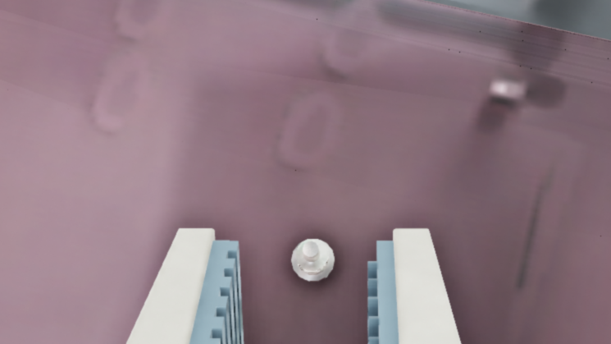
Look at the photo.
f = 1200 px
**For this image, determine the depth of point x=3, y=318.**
6.8 in

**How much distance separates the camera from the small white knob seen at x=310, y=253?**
6.4 in

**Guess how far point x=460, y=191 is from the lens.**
6.8 in

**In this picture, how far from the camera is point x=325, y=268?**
6.7 in

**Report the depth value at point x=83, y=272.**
6.8 in

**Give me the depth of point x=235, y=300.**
5.4 in

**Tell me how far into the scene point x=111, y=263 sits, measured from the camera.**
6.8 in

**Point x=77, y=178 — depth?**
7.0 in

